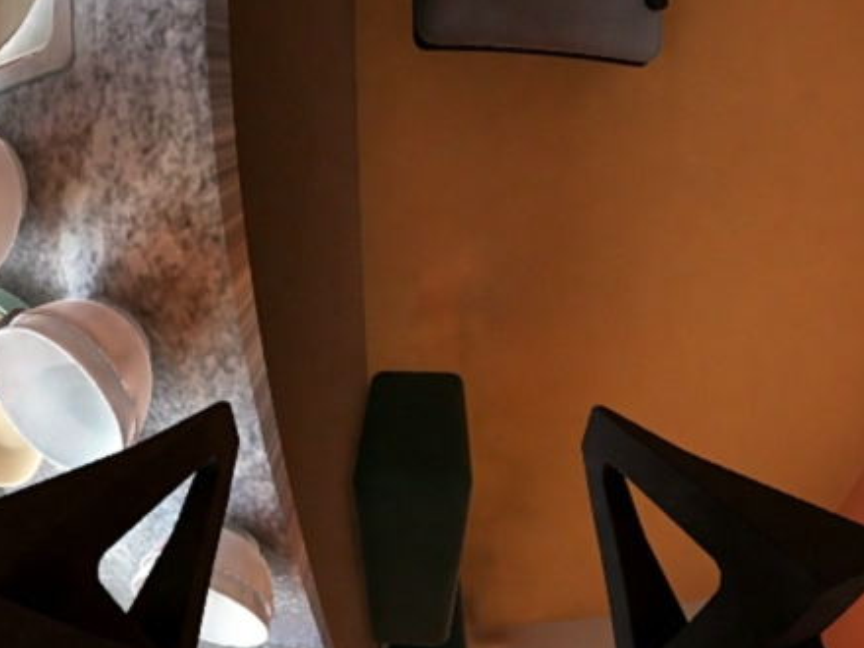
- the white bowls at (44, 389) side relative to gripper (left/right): left
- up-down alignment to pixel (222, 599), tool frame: 320 mm down
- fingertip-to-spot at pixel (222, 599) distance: 374 mm
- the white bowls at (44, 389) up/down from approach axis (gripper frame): 85 mm down
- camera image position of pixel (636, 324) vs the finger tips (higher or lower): higher
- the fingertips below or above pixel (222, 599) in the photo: above
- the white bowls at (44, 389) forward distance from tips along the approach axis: 105 mm
